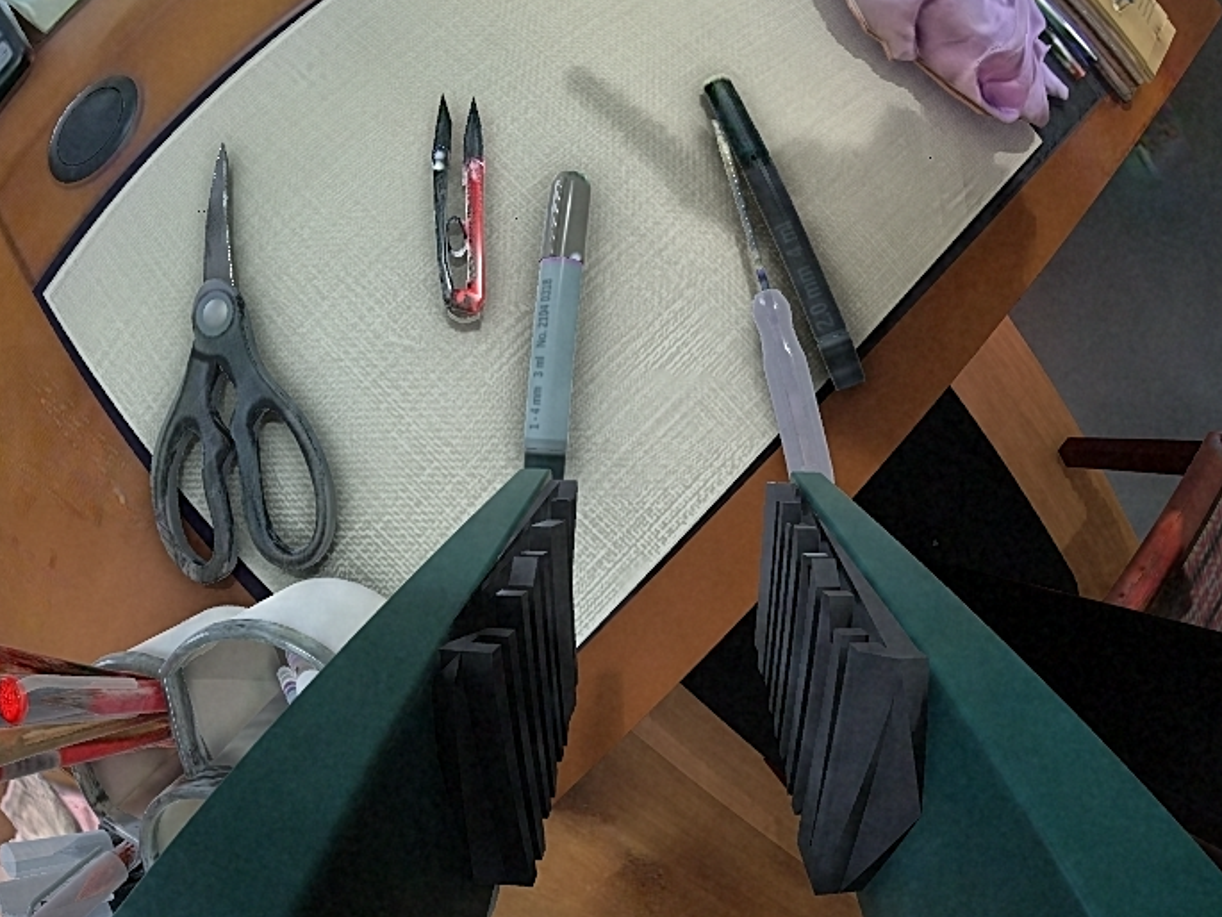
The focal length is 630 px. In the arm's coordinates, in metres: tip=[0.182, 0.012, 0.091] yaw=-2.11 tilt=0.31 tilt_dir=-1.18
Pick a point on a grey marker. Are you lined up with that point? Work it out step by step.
Grey marker: at (546, 407)
Going straight down, the gripper lands at: (581, 494)
Offset right in the image ≈ -0.014 m
Offset up in the image ≈ 0.031 m
Image right, in the arm's axes = (cos(yaw), sin(yaw)) = (cos(-2.11), sin(-2.11)) = (-0.513, -0.858)
Image up, in the arm's axes = (-sin(yaw), cos(yaw)) = (0.858, -0.513)
Move = offset right × image right + offset up × image up = -0.014 × (-0.513, -0.858) + 0.031 × (0.858, -0.513) = (0.034, -0.004) m
New position = tip + move = (0.182, 0.012) + (0.034, -0.004) = (0.216, 0.008) m
Distance to move = √(0.034² + (-0.004)²) = 0.034 m
Lined up (within 0.02 m)? 0.034 ≥ 0.02, so no
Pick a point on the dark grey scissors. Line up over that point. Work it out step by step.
Dark grey scissors: at (220, 352)
Going straight down, the gripper lands at: (581, 494)
Offset right in the image ≈ -0.147 m
Offset up in the image ≈ 0.055 m
Image right, in the arm's axes = (cos(yaw), sin(yaw)) = (cos(-2.11), sin(-2.11)) = (-0.513, -0.858)
Image up, in the arm's axes = (-sin(yaw), cos(yaw)) = (0.858, -0.513)
Move = offset right × image right + offset up × image up = -0.147 × (-0.513, -0.858) + 0.055 × (0.858, -0.513) = (0.123, 0.098) m
New position = tip + move = (0.182, 0.012) + (0.123, 0.098) = (0.305, 0.110) m
Distance to move = √(0.123² + 0.098²) = 0.157 m
Lined up before moving (within 0.02 m)? 0.157 ≥ 0.02, so no
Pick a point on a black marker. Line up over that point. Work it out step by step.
Black marker: at (725, 106)
Going straight down, the gripper lands at: (581, 494)
Offset right in the image ≈ 0.053 m
Offset up in the image ≈ 0.166 m
Image right, in the arm's axes = (cos(yaw), sin(yaw)) = (cos(-2.11), sin(-2.11)) = (-0.513, -0.858)
Image up, in the arm's axes = (-sin(yaw), cos(yaw)) = (0.858, -0.513)
Move = offset right × image right + offset up × image up = 0.053 × (-0.513, -0.858) + 0.166 × (0.858, -0.513) = (0.115, -0.131) m
New position = tip + move = (0.182, 0.012) + (0.115, -0.131) = (0.297, -0.119) m
Distance to move = √(0.115² + (-0.131)²) = 0.174 m
Lined up before moving (within 0.02 m)? 0.174 ≥ 0.02, so no
